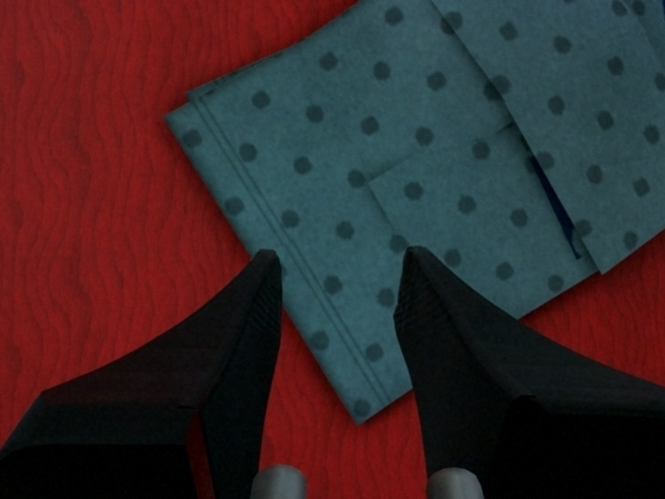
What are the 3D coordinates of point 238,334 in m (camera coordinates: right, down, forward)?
(-0.015, 0.014, 0.076)

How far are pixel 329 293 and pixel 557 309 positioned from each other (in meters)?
0.12

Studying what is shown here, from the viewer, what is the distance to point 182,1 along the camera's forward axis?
22.5 cm

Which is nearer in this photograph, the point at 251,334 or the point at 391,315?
the point at 251,334

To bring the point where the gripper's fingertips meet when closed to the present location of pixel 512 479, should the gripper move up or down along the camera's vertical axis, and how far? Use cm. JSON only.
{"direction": "down", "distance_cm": 1.7}

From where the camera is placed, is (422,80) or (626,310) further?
(626,310)

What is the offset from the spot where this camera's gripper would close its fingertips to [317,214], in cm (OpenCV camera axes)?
(-0.8, -2.6, 9.6)

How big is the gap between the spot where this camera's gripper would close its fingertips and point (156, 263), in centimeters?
12.4

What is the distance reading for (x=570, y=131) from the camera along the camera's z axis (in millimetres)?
214

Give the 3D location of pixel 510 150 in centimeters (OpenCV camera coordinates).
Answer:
(8.1, -4.6, 21.7)

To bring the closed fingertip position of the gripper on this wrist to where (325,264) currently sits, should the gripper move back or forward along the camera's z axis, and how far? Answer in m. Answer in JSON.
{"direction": "forward", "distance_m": 0.094}

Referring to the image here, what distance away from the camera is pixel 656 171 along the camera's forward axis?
8.75 inches

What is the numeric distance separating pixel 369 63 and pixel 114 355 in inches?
6.88

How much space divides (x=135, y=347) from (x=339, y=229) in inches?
4.14

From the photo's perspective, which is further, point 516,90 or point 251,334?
point 516,90

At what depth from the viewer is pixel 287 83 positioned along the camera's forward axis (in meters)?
0.22

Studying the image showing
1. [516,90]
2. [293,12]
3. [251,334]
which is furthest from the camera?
[293,12]

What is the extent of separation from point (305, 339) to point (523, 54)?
0.16 metres

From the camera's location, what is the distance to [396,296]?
0.22 meters

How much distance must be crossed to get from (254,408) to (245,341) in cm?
1.7

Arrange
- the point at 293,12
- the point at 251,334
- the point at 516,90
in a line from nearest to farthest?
1. the point at 251,334
2. the point at 516,90
3. the point at 293,12

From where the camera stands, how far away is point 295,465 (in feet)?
0.70

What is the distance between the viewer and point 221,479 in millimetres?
61

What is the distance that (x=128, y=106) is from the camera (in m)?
0.22

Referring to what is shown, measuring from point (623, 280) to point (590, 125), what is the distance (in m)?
0.08

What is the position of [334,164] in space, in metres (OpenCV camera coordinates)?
(0.001, -0.040, 0.219)

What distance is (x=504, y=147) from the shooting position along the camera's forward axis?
0.713 ft
